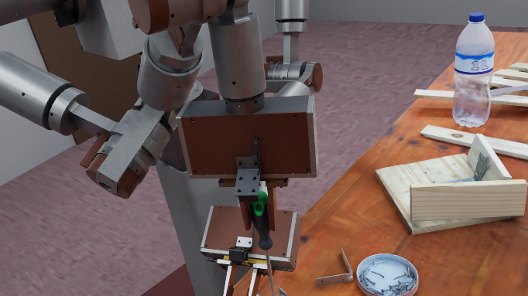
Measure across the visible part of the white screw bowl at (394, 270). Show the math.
Real size ~ 9.6 cm
Edge pixels: (357, 278), (417, 278)
Size in pixels = 417 - 357 = 60 px
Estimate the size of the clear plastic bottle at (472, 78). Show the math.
Real size ~ 24.8 cm
Edge pixels: (470, 127), (476, 22)
Size in pixels = sqrt((476 - 470)**2 + (127 - 22)**2) = 105 px
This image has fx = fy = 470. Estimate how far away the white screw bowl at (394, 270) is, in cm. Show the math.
Depth = focal length * real size / size in pixels = 470 * 9.6 / 60 = 75.2 cm
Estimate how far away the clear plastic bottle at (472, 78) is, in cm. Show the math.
Depth = focal length * real size / size in pixels = 470 * 24.8 / 105 = 111.0 cm
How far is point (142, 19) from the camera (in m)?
0.43
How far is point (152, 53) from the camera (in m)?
0.54
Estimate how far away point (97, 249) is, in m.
2.31
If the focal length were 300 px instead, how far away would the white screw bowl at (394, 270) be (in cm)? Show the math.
Depth = focal length * real size / size in pixels = 300 * 9.6 / 60 = 48.0 cm
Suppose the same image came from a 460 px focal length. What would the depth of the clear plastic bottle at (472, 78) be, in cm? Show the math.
Depth = focal length * real size / size in pixels = 460 * 24.8 / 105 = 108.6 cm
